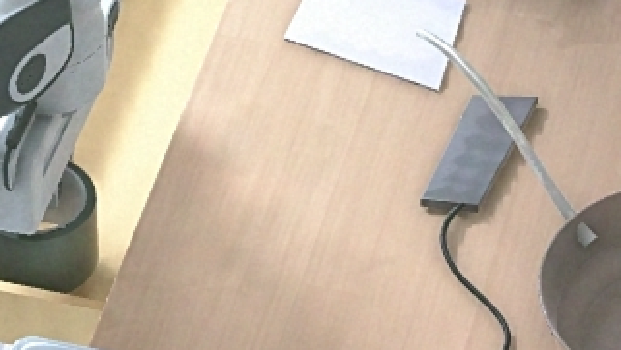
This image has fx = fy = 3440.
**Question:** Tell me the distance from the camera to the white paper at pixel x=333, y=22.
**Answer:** 8.9 ft

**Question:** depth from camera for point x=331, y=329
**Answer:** 8.1 ft

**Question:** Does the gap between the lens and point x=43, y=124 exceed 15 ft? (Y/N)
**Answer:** N

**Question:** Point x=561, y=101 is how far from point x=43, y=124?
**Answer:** 1.3 ft

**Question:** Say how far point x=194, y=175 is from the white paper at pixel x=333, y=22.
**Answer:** 0.6 ft

